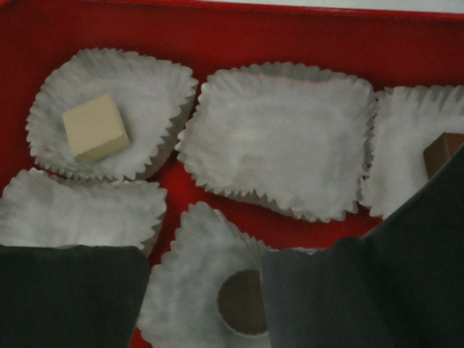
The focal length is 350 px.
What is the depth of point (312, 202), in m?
0.16
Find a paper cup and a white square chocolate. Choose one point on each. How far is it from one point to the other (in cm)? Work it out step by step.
Paper cup: pixel (289, 125), depth ≈ 17.9 cm
White square chocolate: pixel (90, 125), depth ≈ 18.0 cm
Offset across the image ≈ 10.1 cm
Depth offset = 18.0 - 17.9 = 0.1 cm
Straight-line distance = sqrt(offset across the image^2 + depth offset^2) = sqrt(10.1^2 + 0.1^2) = 10.1 cm
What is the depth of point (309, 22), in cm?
13.1
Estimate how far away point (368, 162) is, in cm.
14.1
